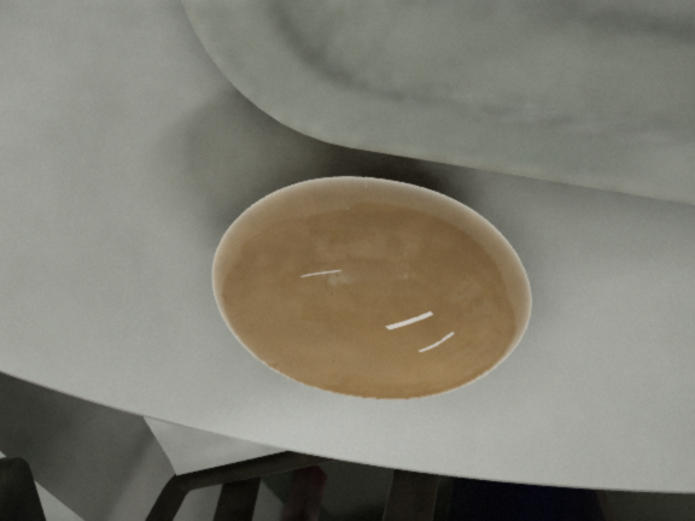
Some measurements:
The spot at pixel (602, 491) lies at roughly 1.143 m from the camera.
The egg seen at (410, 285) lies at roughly 0.106 m from the camera.
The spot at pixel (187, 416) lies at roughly 0.191 m from the camera.
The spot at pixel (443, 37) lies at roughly 0.107 m from the camera.
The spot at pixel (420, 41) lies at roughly 0.106 m from the camera.
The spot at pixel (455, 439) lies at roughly 0.179 m from the camera.
